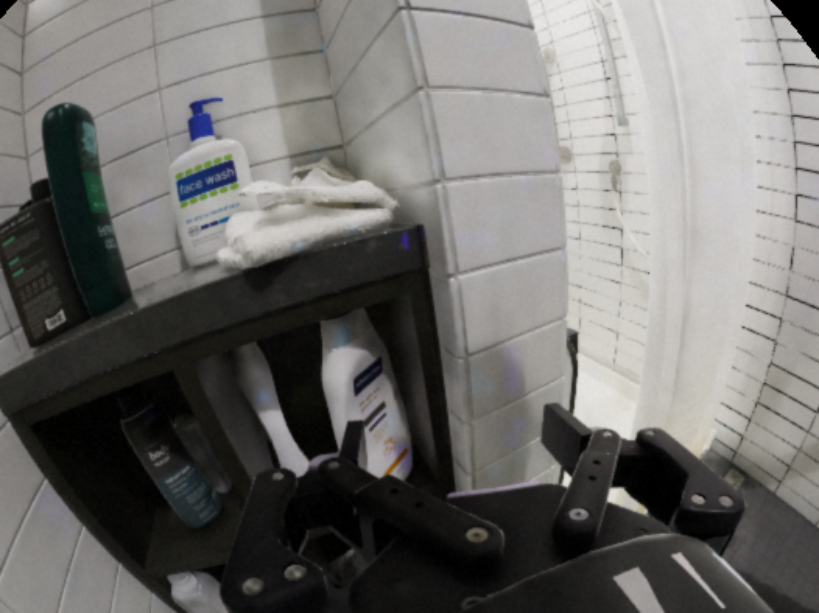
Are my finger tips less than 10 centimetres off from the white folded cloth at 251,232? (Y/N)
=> N
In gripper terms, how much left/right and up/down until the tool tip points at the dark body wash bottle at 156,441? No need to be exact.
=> Left by 28 centimetres and down by 9 centimetres
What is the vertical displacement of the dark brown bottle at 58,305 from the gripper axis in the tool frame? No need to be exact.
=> Up by 6 centimetres
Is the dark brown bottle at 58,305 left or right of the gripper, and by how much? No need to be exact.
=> Left by 36 centimetres
